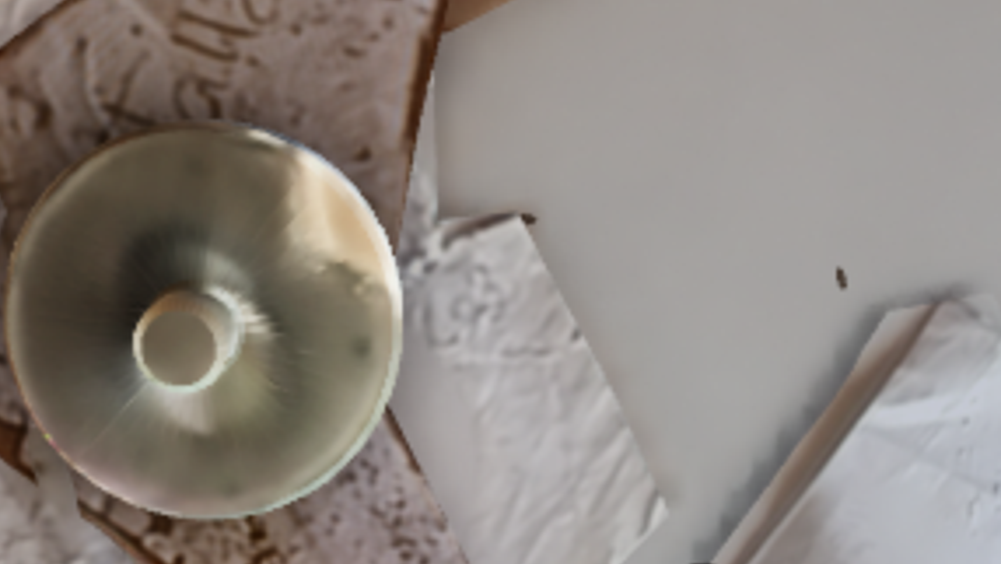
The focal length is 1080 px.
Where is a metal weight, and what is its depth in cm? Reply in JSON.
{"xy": [222, 397], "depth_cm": 18.1}
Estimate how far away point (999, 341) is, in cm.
18.9
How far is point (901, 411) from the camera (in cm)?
19.3
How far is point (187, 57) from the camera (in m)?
0.18
